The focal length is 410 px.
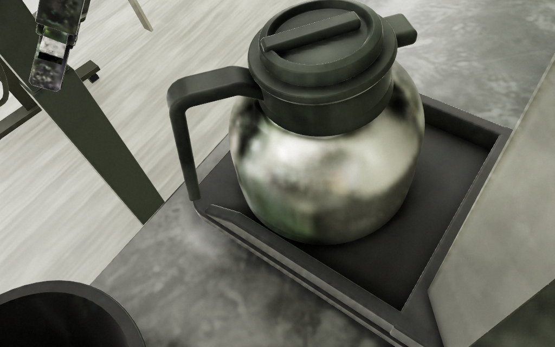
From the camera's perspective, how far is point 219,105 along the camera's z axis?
1708 millimetres

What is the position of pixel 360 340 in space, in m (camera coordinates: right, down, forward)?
(0.069, 0.138, 0.342)

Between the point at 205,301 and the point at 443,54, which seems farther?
the point at 443,54

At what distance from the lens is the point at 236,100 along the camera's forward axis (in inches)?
13.45

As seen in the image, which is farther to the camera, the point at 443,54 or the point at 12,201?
the point at 12,201

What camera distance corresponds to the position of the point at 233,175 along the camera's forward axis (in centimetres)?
42.4

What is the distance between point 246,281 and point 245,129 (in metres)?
0.148

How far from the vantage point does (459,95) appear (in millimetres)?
471

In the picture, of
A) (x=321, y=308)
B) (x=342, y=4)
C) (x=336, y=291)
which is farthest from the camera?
(x=321, y=308)

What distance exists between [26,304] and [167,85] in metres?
1.603

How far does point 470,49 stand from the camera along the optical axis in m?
0.508

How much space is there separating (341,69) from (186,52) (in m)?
1.794

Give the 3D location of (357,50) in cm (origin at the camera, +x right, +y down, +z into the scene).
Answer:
(5.0, -7.6, 25.6)

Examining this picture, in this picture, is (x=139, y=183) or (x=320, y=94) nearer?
(x=320, y=94)

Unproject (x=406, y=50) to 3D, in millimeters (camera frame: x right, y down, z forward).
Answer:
(162, -154, 519)

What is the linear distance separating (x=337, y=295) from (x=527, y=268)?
19.1 centimetres

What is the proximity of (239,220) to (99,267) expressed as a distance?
1.181 m

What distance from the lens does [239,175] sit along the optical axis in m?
0.349

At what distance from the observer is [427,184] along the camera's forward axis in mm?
392

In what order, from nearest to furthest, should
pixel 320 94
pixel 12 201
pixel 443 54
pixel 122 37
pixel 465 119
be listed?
1. pixel 320 94
2. pixel 465 119
3. pixel 443 54
4. pixel 12 201
5. pixel 122 37

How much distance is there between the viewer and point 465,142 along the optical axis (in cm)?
41.3

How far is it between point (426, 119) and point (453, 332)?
0.229 metres

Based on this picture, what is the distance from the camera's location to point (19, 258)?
142.7 centimetres
